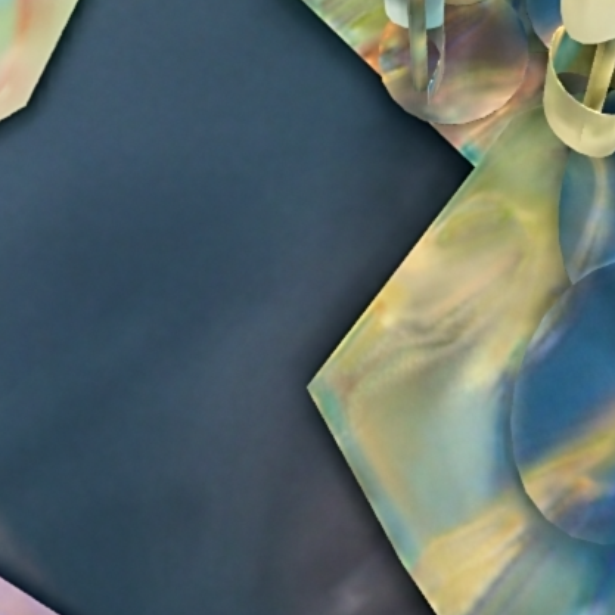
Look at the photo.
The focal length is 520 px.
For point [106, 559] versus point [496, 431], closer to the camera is point [496, 431].
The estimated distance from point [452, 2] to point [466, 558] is 0.161 metres.
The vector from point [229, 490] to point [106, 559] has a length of 0.041 metres.
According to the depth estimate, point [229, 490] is 0.145 metres from the camera.
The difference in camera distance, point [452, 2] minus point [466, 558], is 0.052 metres.
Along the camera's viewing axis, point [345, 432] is 0.134 metres out.
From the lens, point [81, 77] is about 0.210 metres away.
